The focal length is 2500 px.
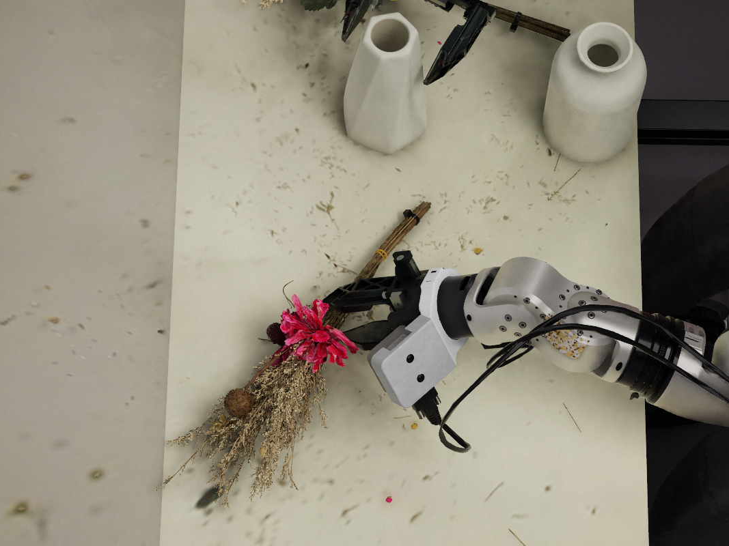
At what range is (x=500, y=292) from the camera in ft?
6.155

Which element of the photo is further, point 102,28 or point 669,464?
point 669,464

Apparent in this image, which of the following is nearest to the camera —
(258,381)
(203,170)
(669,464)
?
(258,381)

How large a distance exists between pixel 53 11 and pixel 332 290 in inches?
13.93

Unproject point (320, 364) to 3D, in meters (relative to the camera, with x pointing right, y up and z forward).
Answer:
(-0.035, -0.072, 1.973)

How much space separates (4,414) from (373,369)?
12.30 inches

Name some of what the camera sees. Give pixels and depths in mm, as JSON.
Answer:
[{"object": "white vase", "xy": [387, 87], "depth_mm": 2006}, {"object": "flower bouquet", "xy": [303, 332], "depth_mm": 1969}]

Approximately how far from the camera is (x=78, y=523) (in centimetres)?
196.3

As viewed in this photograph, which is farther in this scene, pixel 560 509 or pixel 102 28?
pixel 102 28

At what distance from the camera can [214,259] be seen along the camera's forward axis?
2054 millimetres

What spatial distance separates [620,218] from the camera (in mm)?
2076

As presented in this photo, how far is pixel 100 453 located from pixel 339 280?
0.243 m

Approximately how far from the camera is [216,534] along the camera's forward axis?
1.960 m

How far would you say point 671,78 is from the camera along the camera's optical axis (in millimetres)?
3019

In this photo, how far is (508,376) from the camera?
201.8 centimetres

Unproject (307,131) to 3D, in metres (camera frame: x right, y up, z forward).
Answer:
(-0.048, 0.119, 2.102)

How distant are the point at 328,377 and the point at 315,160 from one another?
0.195 meters

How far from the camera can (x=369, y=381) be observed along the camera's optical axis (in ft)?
6.608
